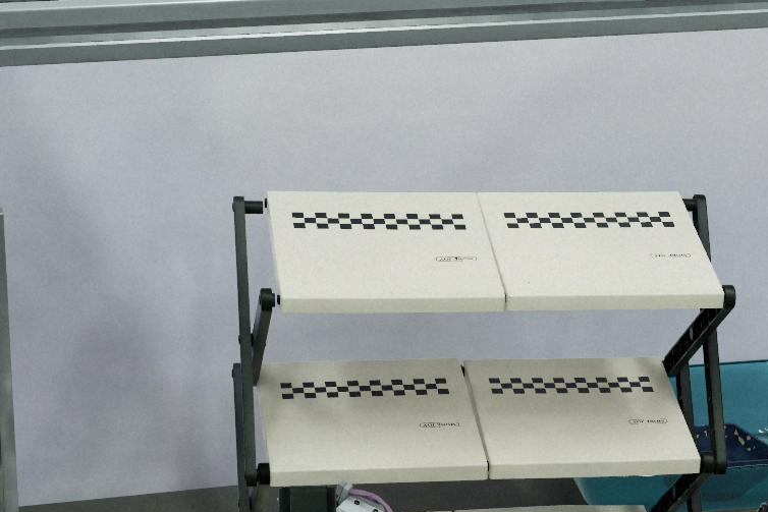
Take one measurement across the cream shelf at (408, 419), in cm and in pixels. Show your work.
Real size: about 53.0 cm
Opposite edges: (235, 419), (724, 419)
Size in pixels = 724 - 235 = 489 px
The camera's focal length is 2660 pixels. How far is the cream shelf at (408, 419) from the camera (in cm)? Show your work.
Distance = focal length * real size / size in pixels = 2660 * 53.0 / 489 = 288.3 cm
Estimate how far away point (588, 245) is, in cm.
283.4
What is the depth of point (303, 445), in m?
2.826
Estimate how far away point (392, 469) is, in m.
2.801
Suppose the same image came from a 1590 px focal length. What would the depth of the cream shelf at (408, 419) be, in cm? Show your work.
Distance = focal length * real size / size in pixels = 1590 * 53.0 / 489 = 172.3 cm
